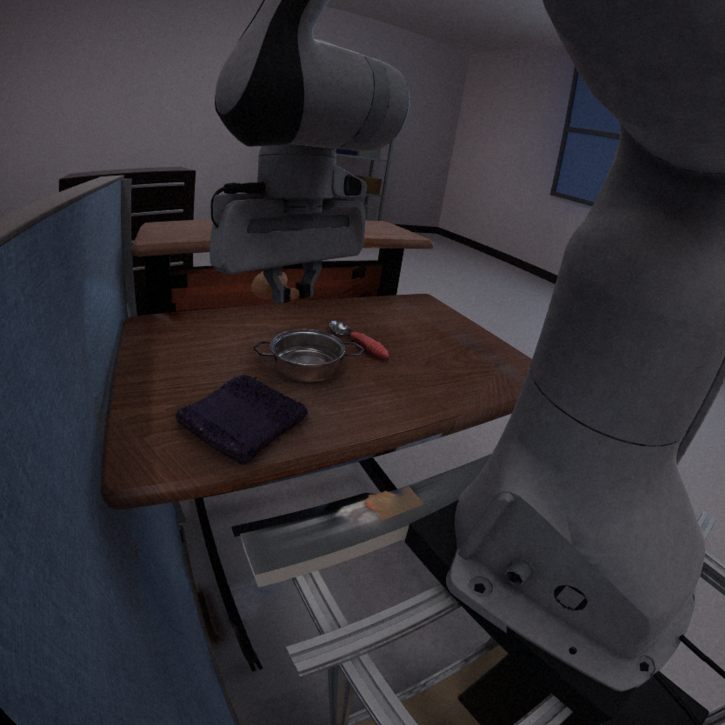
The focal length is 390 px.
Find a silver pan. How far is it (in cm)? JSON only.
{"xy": [288, 349], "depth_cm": 52.7}
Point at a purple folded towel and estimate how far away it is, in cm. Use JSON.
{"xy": [250, 414], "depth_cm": 36.9}
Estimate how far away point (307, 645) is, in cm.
17.9
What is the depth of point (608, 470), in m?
0.173
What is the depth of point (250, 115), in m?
0.232
